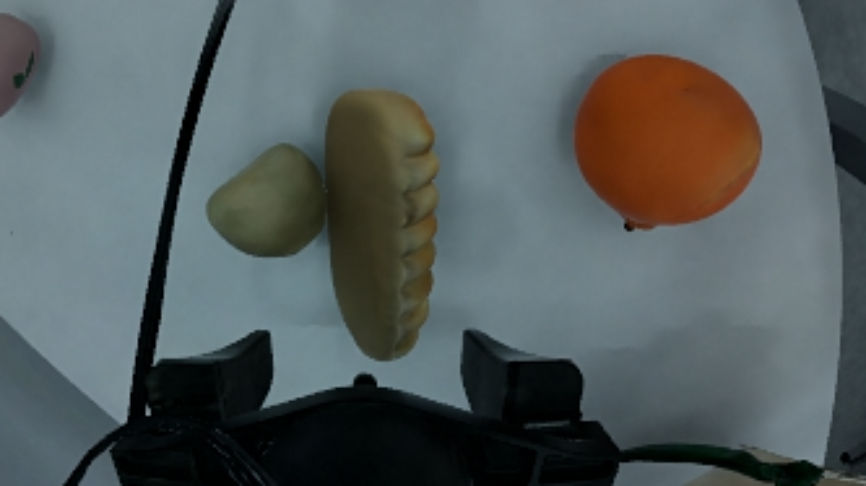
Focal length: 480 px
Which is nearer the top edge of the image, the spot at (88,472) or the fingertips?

the fingertips

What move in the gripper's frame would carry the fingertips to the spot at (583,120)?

right: 3.8 inches; up: 4.0 inches; forward: 0.7 inches

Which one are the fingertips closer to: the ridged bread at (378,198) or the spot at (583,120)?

the ridged bread at (378,198)

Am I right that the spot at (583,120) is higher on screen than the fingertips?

yes

